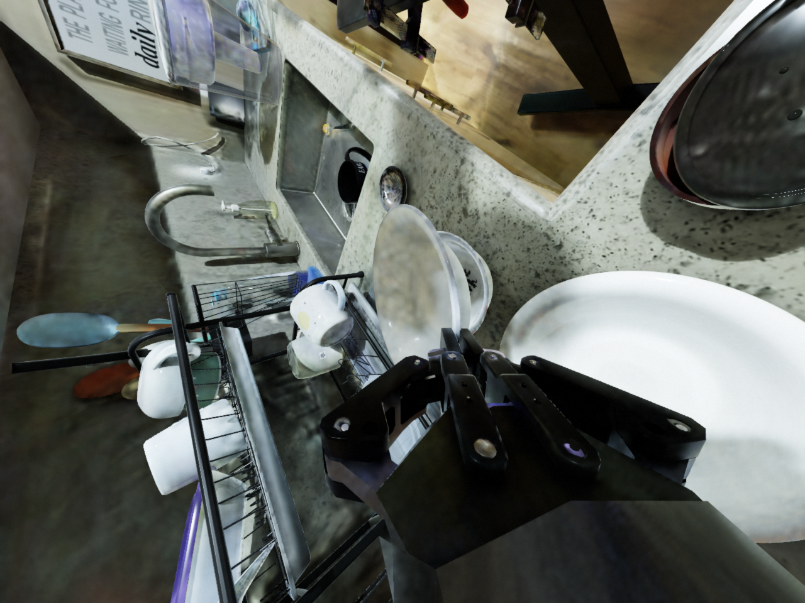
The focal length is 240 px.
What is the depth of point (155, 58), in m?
0.81
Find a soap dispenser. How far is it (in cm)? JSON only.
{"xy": [257, 211], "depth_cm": 89.2}
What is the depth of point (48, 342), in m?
0.38
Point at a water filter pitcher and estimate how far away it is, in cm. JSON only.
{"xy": [236, 73], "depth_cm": 64.1}
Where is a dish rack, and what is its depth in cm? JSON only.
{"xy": [281, 508], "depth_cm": 27.5}
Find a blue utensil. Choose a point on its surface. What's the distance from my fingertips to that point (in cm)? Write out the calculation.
Where the fingertips would meet: at (454, 342), depth ≈ 16.8 cm
Blue utensil: at (49, 326), depth ≈ 38.4 cm
Ahead = object depth − fingertip depth = 38.4 − 16.8 = 21.6 cm
Right of the fingertips ≈ -59.9 cm
Down from the fingertips ≈ 1.2 cm
Total distance = √(ahead² + right² + down²) = √(21.6² + (-59.9)² + 1.2²) = 63.7 cm
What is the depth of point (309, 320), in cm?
45.0
